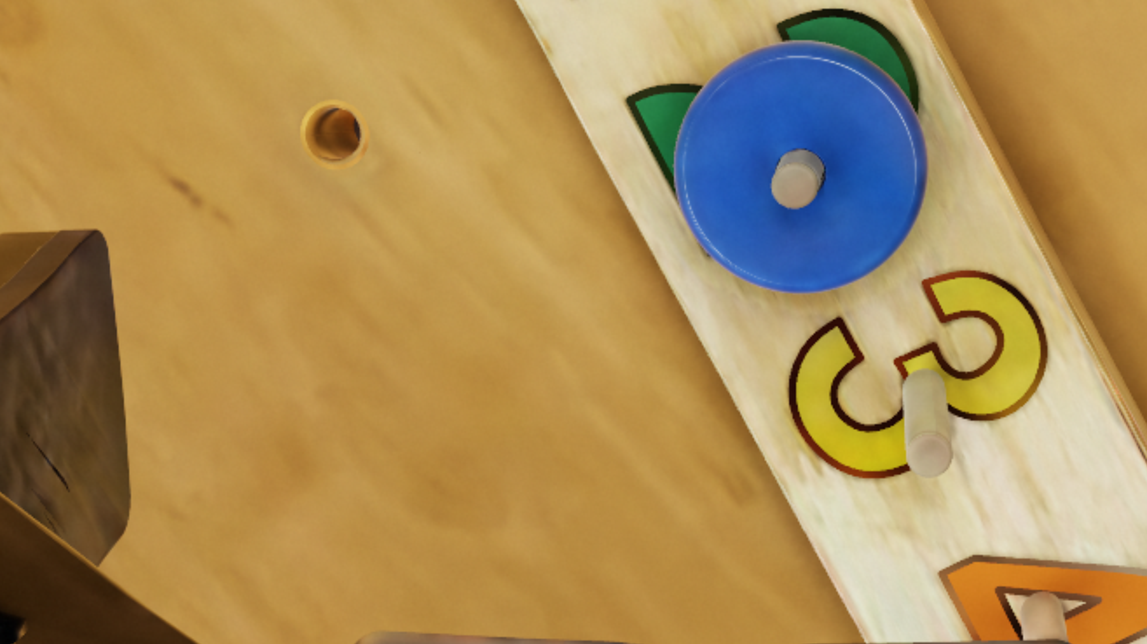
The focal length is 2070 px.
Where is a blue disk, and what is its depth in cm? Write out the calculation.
Position in the image: (821, 109)
Edges: (674, 166), (928, 166)
Apparent size = 928 - 674 = 254 px
Physical size ≈ 3.8 cm
Depth = focal length × physical size / apparent size = 2070 × 3.8 / 254 = 31.0 cm
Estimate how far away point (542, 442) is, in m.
0.343
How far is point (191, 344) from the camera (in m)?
0.343
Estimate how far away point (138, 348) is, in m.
0.344
